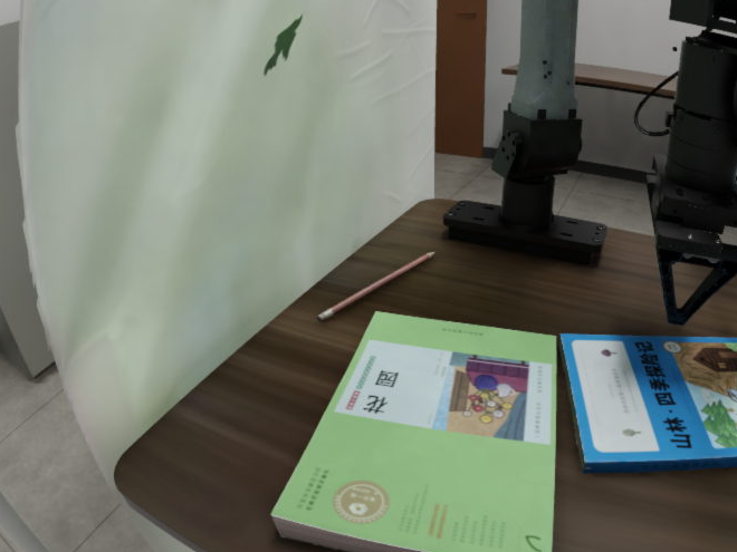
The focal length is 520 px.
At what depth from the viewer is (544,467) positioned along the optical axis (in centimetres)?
30.8

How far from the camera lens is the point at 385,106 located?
2.036 ft

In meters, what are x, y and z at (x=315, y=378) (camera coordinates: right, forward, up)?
(-0.046, 0.432, -0.086)

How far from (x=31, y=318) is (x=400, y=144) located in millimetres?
1548

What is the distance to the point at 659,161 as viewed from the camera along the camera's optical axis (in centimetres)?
36.5

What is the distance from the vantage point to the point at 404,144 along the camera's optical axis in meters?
0.695

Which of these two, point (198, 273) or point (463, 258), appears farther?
point (463, 258)

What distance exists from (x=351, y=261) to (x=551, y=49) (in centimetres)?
32.7

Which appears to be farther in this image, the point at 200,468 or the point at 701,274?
the point at 701,274

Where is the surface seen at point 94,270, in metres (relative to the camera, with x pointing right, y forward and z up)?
(-0.183, 0.315, 0.006)

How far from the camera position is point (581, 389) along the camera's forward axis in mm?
370

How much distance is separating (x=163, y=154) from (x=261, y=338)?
0.699ft

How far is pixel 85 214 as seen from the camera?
0.966ft

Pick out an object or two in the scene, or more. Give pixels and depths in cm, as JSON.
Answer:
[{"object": "blue book", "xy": [735, 399], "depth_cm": 33.2}, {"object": "curtain", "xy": [274, 113], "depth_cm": 43.5}]

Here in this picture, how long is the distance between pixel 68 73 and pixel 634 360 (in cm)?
45.9

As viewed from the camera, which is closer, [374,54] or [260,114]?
[260,114]

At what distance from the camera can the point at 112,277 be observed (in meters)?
0.330

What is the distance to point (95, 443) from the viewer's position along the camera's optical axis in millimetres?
336
